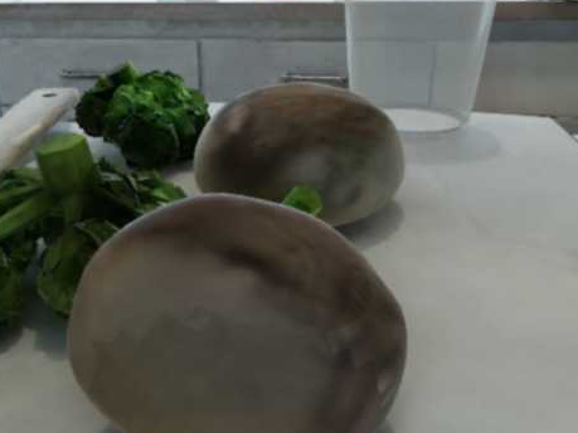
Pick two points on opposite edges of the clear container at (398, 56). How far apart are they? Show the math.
Physical span ≈ 5.7 cm
Opposite edges: (347, 56), (483, 56)
Span in pixels = 483 - 347 = 136 px
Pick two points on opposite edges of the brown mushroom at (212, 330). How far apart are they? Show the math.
Physical span ≈ 4.7 cm
Opposite edges: (78, 285), (397, 392)
Span in pixels = sqrt((397 - 78)^2 + (392 - 285)^2) = 336 px
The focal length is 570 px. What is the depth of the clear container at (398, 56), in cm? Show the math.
Distance from the camera = focal length * physical span / span in pixels = 570 * 5.7 / 136 = 23.9 cm
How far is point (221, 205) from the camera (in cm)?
8.7
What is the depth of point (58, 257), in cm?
11.8
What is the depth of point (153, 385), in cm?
7.1
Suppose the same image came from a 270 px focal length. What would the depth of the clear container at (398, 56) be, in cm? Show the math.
Distance from the camera = focal length * physical span / span in pixels = 270 * 5.7 / 136 = 11.3 cm
